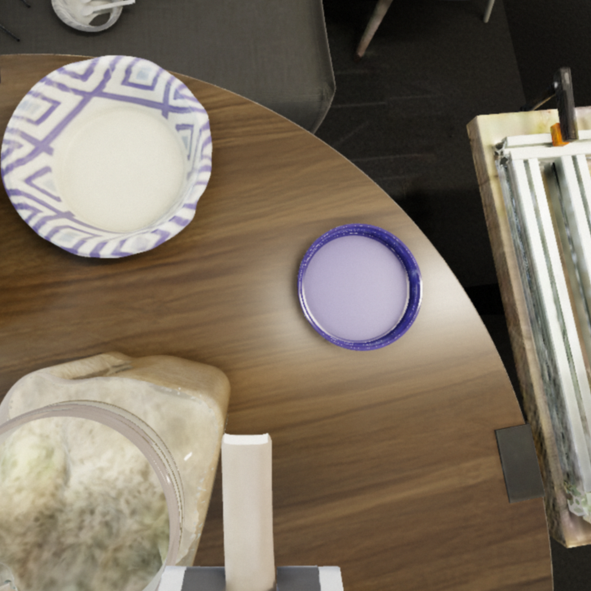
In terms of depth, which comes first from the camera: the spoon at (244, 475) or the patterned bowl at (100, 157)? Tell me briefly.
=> The spoon is closer.
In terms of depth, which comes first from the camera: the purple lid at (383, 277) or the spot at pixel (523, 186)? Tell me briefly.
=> The purple lid at (383, 277) is closer.
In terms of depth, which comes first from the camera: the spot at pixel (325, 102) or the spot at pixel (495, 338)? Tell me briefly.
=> The spot at pixel (325, 102) is closer.
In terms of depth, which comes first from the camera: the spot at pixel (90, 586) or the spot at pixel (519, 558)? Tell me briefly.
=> The spot at pixel (90, 586) is closer.
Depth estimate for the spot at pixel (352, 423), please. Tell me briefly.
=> 31.8 centimetres or so.
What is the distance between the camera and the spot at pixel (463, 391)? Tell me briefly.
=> Approximately 32.9 centimetres.
